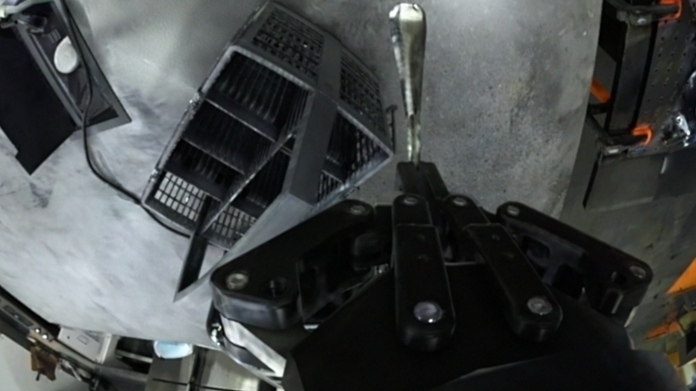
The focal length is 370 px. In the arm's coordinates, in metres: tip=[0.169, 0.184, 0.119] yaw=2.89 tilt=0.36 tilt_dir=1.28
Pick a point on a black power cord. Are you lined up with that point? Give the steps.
Black power cord: at (83, 62)
Where the gripper would land: (389, 15)
Gap right in the picture: about -0.342 m
Gap up in the picture: about -0.030 m
Picture right, in the arm's axes = (cos(yaw), sin(yaw)) = (cos(2.89), sin(2.89)) = (-0.969, 0.249)
Picture up, in the arm's axes = (-sin(yaw), cos(yaw)) = (-0.249, -0.969)
Move = gap right * picture right + gap up * picture up = -0.342 * (-0.969, 0.249) + (-0.030) * (-0.249, -0.969) = (0.339, -0.056) m
Goal = tip + move = (0.169, 0.184) + (0.339, -0.056) = (0.508, 0.128) m
Distance to move = sqrt(0.339^2 + (-0.056)^2) = 0.344 m
Lined up (within 0.02 m)? 0.344 >= 0.02, so no
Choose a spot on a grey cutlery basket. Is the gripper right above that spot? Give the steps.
Grey cutlery basket: at (240, 138)
Where the gripper would land: (389, 15)
Gap right in the picture: about -0.134 m
Gap up in the picture: about -0.093 m
Picture right, in the arm's axes = (cos(yaw), sin(yaw)) = (cos(2.89), sin(2.89)) = (-0.969, 0.249)
Picture up, in the arm's axes = (-sin(yaw), cos(yaw)) = (-0.249, -0.969)
Move = gap right * picture right + gap up * picture up = -0.134 * (-0.969, 0.249) + (-0.093) * (-0.249, -0.969) = (0.153, 0.057) m
Goal = tip + move = (0.169, 0.184) + (0.153, 0.057) = (0.322, 0.241) m
Distance to move = sqrt(0.153^2 + 0.057^2) = 0.163 m
Lined up (within 0.02 m)? 0.163 >= 0.02, so no
